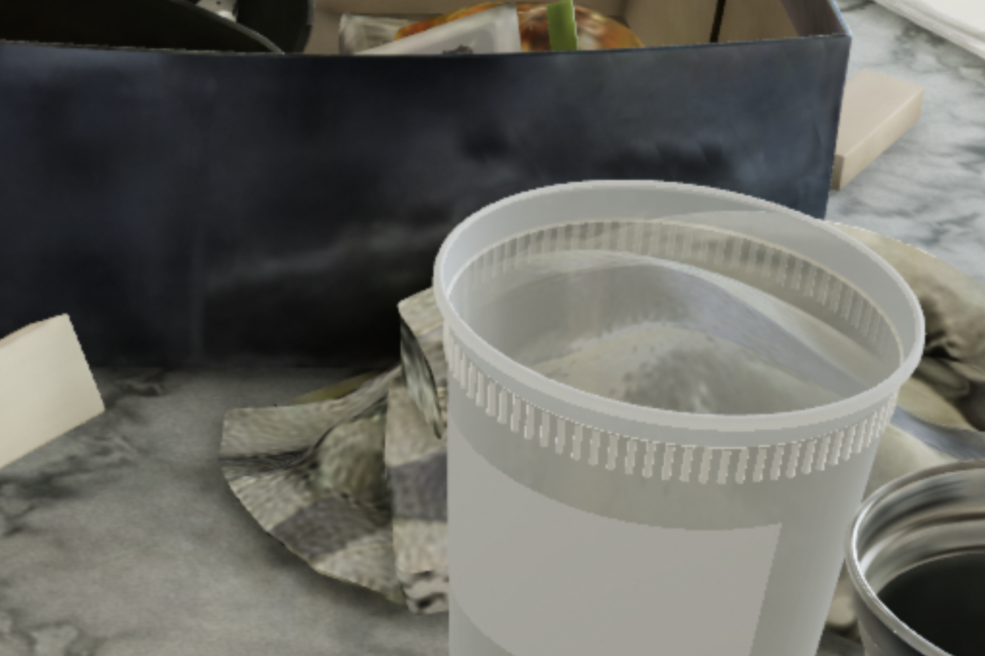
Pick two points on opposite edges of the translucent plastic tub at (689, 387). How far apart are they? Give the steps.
Real size ≈ 10.0 cm
Edge pixels: (447, 470), (870, 470)
Size in pixels = 870 - 447 = 423 px
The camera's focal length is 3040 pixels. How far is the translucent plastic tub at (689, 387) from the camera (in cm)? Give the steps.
Distance from the camera = focal length * real size / size in pixels = 3040 * 10.0 / 423 = 71.9 cm
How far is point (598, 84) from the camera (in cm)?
90.3
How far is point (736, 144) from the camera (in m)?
0.924
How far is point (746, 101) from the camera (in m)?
0.917
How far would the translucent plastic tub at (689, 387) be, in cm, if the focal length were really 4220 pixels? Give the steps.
Distance from the camera = focal length * real size / size in pixels = 4220 * 10.0 / 423 = 99.8 cm
